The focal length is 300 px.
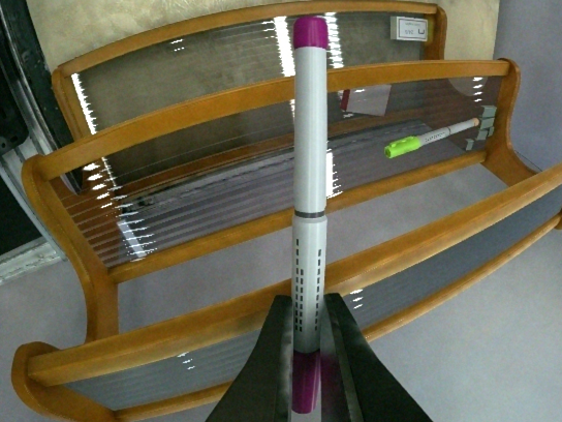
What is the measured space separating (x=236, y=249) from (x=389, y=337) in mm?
210

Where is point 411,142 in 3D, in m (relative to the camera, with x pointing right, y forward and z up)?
(0.127, 0.274, 0.068)

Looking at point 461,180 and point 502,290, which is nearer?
point 502,290

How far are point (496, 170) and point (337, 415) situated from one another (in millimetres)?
397

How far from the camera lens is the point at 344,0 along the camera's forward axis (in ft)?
0.948

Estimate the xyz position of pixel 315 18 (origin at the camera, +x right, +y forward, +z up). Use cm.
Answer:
(0.9, 6.7, 4.9)

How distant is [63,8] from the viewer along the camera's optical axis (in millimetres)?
213

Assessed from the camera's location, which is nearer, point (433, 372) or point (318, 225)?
point (318, 225)

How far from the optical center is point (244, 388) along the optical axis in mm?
60

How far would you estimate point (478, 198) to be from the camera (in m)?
0.390

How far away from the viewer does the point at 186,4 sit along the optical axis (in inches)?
10.48

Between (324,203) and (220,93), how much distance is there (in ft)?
0.482

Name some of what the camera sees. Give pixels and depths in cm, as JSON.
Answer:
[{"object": "small white box", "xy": [417, 30], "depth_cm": 34.7}]

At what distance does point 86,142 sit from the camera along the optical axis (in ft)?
0.571

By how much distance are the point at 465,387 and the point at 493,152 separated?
289mm

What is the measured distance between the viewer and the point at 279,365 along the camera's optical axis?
0.219 ft

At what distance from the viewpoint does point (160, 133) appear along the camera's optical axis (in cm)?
19.3
